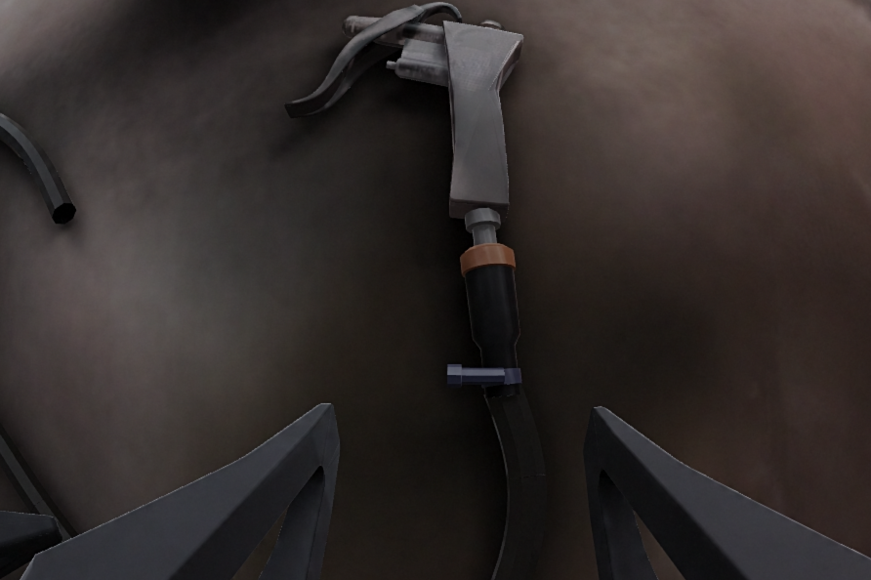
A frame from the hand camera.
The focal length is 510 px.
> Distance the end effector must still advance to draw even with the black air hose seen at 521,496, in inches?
About 1.3 inches.
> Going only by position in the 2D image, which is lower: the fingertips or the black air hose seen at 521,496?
The black air hose seen at 521,496.
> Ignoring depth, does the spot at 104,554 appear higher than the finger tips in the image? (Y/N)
N.
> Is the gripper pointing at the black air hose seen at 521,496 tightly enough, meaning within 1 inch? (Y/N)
N.
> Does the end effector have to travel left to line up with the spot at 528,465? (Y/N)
N.
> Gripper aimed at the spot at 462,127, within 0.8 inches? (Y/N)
N.
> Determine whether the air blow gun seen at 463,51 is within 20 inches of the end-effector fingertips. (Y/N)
Y.
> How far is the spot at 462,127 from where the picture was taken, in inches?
About 8.0 inches.
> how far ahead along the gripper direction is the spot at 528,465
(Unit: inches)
About 1.6 inches.
